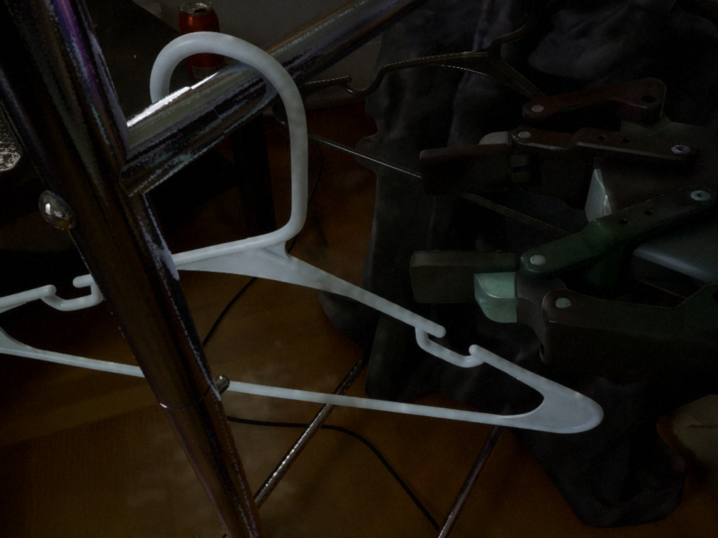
Input: the depth at the white clothes hanger at (568, 407) (centimetres)?
Output: 32.1 centimeters
Input: distance from camera to the black clothes hanger at (491, 62) (centimetres)?
Output: 38.9 centimeters
Input: Looking at this photo, is the metal clothes rack at (80, 109) or the spot at (170, 260) farther from where the picture was taken?
Output: The spot at (170, 260)
Input: Does the spot at (167, 134) lie beyond 27 centimeters of the camera? Yes or no?
Output: No
